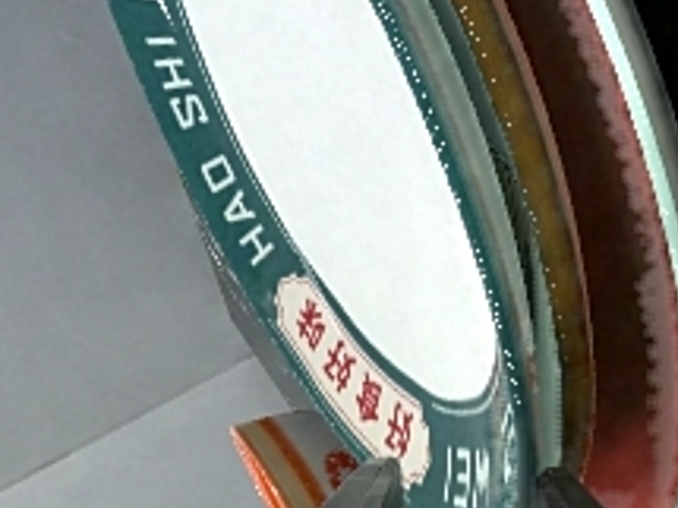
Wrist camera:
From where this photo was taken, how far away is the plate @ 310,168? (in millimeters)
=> About 242 millimeters from the camera.
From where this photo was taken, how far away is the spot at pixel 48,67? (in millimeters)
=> About 560 millimeters from the camera.
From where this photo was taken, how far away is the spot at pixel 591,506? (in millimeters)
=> About 116 millimeters from the camera.
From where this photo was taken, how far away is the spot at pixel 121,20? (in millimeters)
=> About 273 millimeters from the camera.
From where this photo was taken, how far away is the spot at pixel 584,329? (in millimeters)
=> About 124 millimeters from the camera.
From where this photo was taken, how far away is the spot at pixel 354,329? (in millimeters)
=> About 252 millimeters from the camera.
